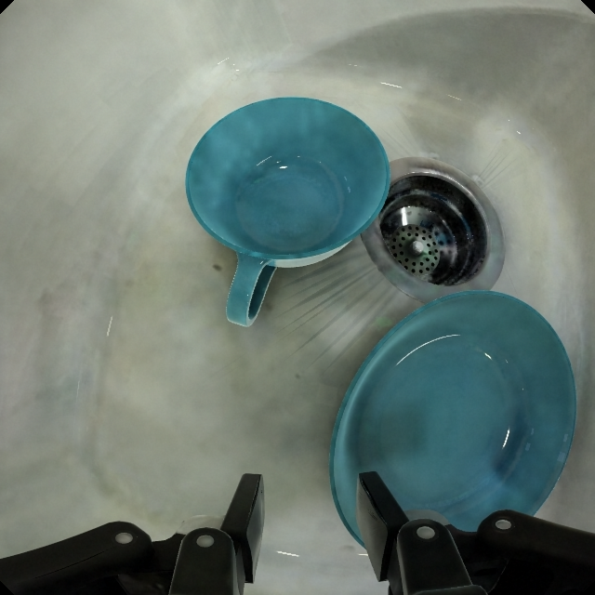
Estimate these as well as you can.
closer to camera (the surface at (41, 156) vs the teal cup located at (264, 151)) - The surface at (41, 156)
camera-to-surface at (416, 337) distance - 14 cm
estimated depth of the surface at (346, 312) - 16 cm
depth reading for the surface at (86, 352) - 15 cm
